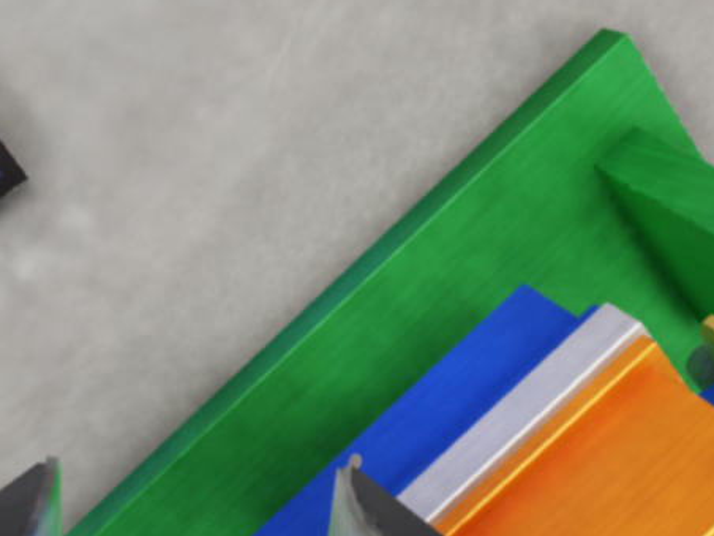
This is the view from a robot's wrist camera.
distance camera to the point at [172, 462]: 0.260m
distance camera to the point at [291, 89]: 0.253m
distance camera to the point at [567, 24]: 0.277m
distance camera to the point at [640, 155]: 0.274m
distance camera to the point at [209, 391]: 0.270m
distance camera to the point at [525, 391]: 0.203m
